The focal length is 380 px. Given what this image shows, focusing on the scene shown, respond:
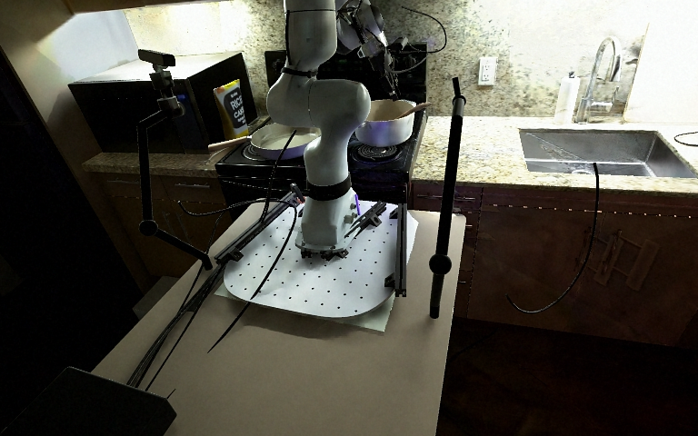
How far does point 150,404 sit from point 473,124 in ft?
5.145

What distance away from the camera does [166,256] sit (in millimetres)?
2078

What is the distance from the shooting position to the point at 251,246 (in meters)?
1.041

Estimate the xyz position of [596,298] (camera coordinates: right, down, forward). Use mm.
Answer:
(973, 316, 1484)

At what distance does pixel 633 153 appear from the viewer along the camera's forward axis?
5.115ft

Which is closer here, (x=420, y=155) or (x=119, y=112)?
(x=420, y=155)

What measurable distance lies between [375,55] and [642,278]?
126.1cm

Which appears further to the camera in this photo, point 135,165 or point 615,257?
point 135,165

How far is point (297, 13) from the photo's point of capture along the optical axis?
2.551 ft

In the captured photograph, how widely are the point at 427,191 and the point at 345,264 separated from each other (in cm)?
58.7

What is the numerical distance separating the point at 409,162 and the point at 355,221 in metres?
0.407

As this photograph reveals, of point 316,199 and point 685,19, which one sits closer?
point 316,199

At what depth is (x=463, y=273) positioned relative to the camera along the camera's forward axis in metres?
1.585

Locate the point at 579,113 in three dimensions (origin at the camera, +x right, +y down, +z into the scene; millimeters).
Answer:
(964, -439, 1580)

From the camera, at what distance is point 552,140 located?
5.295ft

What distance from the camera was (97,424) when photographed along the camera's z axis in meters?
0.621

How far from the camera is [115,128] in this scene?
67.88 inches
